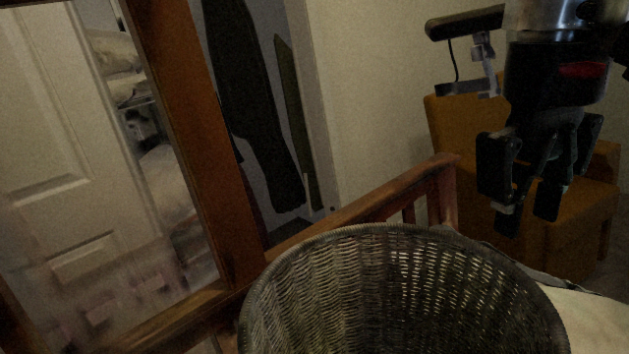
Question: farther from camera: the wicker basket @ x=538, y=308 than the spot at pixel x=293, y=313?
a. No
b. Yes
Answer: a

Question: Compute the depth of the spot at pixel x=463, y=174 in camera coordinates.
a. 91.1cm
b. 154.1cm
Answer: b

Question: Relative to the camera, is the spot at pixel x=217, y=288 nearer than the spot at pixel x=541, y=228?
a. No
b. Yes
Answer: b

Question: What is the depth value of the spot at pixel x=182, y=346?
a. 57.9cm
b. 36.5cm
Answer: a

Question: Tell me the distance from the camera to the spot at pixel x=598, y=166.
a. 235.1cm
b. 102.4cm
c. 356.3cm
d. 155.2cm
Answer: d

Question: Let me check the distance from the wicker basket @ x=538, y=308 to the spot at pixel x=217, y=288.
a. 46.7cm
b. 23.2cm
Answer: a

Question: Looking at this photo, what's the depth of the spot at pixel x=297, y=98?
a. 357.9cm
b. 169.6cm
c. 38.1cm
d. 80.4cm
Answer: b

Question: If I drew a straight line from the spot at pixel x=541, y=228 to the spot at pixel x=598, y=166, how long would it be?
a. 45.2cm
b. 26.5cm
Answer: a

